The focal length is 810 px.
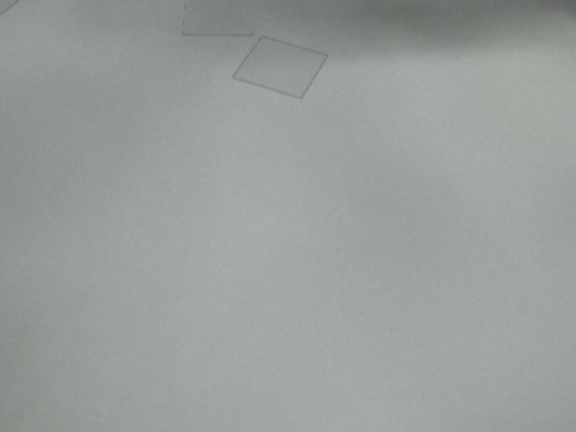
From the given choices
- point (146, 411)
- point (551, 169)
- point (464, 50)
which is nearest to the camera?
point (146, 411)

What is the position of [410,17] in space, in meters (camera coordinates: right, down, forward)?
(0.088, -0.143, 0.588)

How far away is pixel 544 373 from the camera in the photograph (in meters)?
0.408

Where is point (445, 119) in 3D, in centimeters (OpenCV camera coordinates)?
(10.1, -6.2, 52.2)

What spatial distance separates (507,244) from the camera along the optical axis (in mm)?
459

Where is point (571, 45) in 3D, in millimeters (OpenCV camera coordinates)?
(198, -119, 571)

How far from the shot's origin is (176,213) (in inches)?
18.47

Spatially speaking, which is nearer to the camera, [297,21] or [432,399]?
[432,399]

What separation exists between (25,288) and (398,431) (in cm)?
21.0

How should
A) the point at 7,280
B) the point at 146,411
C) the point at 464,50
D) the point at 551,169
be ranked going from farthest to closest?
the point at 464,50, the point at 551,169, the point at 7,280, the point at 146,411

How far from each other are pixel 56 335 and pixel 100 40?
0.779 ft

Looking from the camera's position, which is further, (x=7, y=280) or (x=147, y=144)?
(x=147, y=144)

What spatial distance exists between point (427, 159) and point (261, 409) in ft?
0.636

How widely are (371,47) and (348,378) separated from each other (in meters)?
0.257

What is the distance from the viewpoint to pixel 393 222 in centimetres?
46.8

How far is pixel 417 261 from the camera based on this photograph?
1.479 feet

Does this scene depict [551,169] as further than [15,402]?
Yes

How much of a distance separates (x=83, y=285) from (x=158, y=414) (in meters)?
0.089

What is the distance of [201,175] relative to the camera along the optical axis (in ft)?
1.603

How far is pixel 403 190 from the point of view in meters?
0.483

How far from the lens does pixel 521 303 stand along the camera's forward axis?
43.4cm

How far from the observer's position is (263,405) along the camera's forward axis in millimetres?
394

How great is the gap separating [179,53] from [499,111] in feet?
0.717
